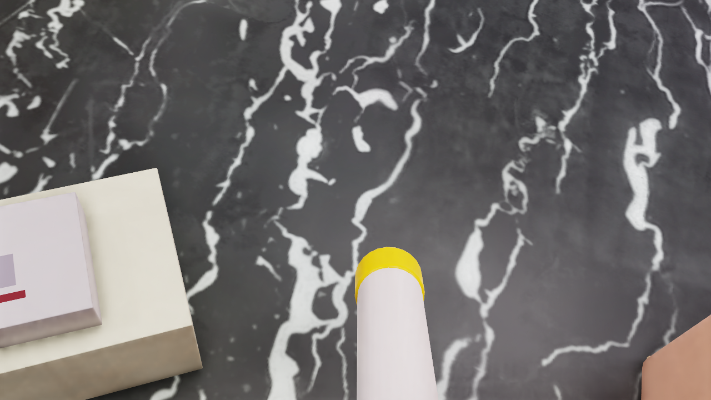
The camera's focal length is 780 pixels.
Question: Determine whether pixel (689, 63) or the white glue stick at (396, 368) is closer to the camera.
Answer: Going with the white glue stick at (396, 368).

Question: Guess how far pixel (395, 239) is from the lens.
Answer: 284 millimetres, roughly.

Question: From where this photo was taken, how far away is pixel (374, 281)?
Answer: Around 146 millimetres.

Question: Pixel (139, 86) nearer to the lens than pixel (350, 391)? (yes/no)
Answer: no

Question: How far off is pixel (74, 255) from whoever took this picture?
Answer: Pixel (74, 255) sits about 208 millimetres away.

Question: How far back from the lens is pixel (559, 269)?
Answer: Pixel (559, 269) sits about 286 millimetres away.

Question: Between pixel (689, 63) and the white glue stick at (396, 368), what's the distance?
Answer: Looks like 274 millimetres.

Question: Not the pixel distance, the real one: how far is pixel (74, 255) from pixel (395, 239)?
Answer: I get 117 millimetres.

